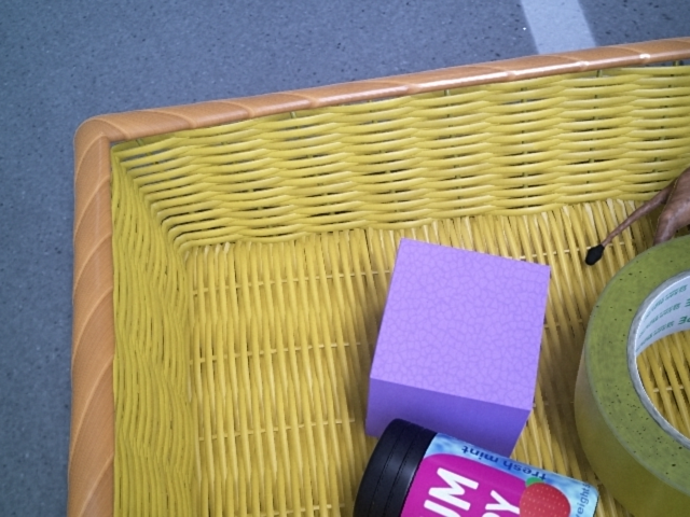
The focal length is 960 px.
distance camera the toy lion @ 688,204
Approx. 15.1 in
distance camera pixel 630,30
Approx. 19.0 in
distance camera pixel 299,435
Approx. 14.6 in
distance camera pixel 134,29
Approx. 20.6 in
distance camera pixel 4,432
Approx. 15.9 in
